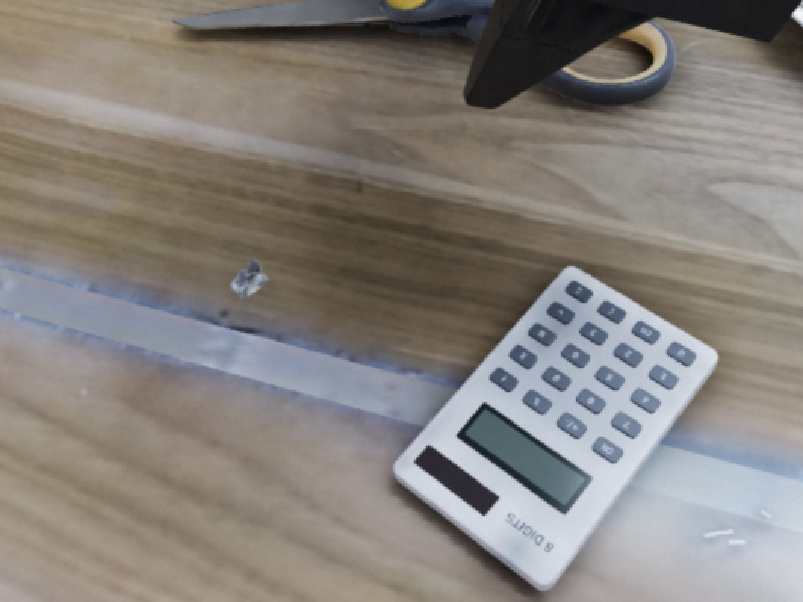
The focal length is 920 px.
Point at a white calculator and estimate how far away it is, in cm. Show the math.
Location: (558, 431)
Opposite edges: (466, 533), (638, 305)
Size in the image = sqrt((638 - 466)^2 + (533 - 305)^2) = 286 px
Physical size ≈ 8.6 cm
Depth = focal length * physical size / size in the image = 920 * 8.6 / 286 = 27.7 cm
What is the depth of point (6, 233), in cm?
32.6
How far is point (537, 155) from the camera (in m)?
0.324
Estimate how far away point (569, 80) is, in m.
0.328
